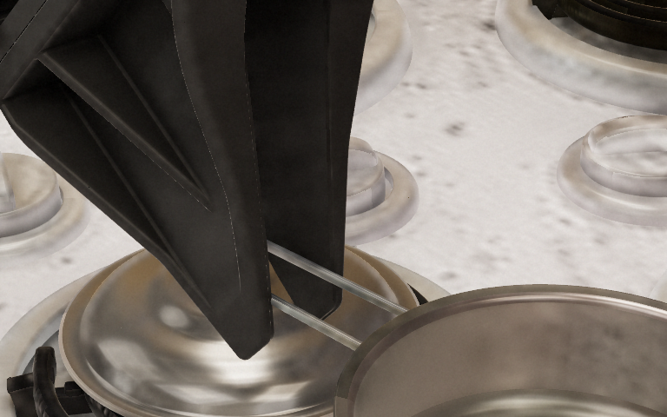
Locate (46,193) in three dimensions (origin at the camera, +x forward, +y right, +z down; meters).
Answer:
(0.572, -0.081, -0.004)

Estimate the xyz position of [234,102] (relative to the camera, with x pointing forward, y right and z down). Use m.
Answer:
(0.412, -0.020, -0.022)

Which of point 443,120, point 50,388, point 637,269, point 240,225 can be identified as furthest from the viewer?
point 443,120

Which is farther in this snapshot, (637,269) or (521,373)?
(637,269)

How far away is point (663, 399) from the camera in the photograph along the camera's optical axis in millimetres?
437

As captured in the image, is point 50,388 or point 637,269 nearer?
point 50,388

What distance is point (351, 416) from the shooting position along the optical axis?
1.281ft

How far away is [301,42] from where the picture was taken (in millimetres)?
433

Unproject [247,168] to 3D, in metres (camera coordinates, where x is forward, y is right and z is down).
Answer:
(0.420, -0.018, -0.008)

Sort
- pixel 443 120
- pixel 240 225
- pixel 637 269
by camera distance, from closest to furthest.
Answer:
pixel 240 225 < pixel 637 269 < pixel 443 120

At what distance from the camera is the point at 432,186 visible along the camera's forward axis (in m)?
0.594

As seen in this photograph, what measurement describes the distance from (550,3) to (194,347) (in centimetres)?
24.7

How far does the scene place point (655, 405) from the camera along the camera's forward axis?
0.438 meters

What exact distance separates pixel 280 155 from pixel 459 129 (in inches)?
7.21

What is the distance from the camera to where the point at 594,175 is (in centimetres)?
58.4

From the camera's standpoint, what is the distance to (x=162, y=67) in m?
0.423

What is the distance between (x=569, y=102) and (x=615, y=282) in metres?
0.105

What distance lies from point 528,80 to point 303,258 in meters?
0.218

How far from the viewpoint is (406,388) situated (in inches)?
16.78

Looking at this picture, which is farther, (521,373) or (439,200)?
(439,200)

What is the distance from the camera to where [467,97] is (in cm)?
64.2

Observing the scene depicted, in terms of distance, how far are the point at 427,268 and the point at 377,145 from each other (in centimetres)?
7.1

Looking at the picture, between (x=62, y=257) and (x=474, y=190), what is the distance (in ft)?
0.398
